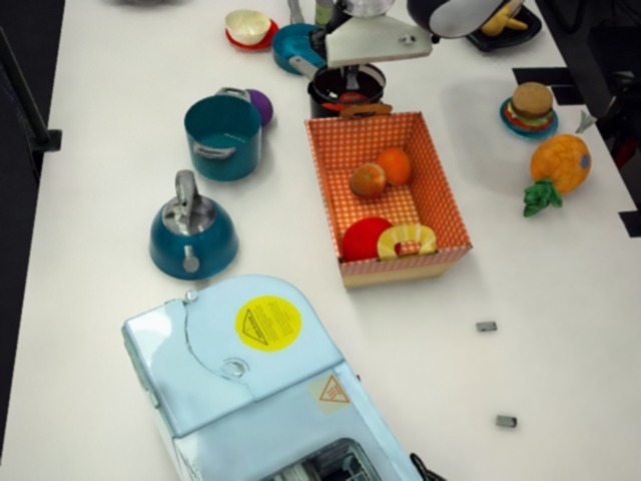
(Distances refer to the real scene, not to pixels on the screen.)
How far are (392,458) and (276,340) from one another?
0.157 m

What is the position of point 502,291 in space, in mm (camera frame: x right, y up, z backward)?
(257, -71, -1016)

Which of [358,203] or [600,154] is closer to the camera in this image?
[358,203]

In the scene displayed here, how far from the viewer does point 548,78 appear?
1.298 m

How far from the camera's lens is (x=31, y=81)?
231.0 cm

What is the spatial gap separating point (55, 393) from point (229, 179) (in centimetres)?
39.7

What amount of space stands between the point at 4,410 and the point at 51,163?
0.814 metres

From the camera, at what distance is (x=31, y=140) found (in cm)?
111.9

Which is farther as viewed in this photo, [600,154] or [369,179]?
[600,154]

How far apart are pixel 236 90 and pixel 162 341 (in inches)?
20.82

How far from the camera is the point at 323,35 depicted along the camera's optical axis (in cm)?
99.8

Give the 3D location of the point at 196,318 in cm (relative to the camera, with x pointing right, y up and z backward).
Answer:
(-12.3, -7.7, -71.8)

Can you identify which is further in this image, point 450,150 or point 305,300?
point 450,150

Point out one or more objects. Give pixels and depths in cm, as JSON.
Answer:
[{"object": "teal pot", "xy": [223, 144], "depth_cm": 114.8}, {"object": "teal kettle", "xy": [181, 261], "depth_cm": 96.3}, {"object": "orange plush fruit", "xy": [564, 152], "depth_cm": 107.4}, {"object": "cream bowl", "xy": [240, 29], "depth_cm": 131.3}]

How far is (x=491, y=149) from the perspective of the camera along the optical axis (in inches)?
46.53

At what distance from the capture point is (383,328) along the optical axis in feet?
3.174

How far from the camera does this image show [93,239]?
1.023m

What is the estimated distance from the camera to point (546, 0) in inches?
107.20
